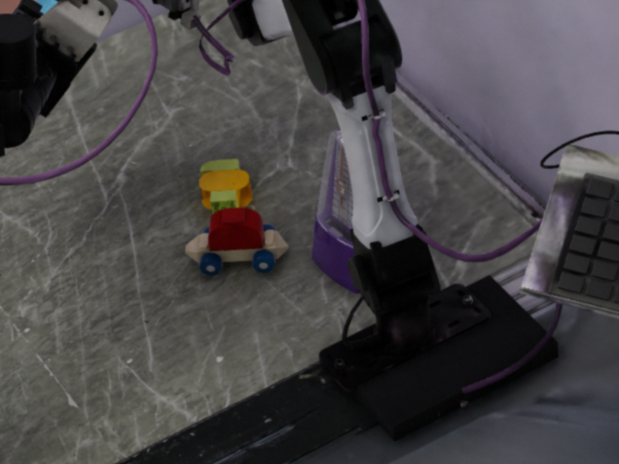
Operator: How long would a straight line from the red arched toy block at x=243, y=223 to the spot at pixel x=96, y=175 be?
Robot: ~0.28 m
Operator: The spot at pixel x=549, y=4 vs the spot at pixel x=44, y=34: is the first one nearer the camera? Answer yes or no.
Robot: no
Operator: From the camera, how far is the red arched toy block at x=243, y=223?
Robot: ~2.91 m
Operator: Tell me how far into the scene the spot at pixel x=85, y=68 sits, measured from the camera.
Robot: ~3.27 m
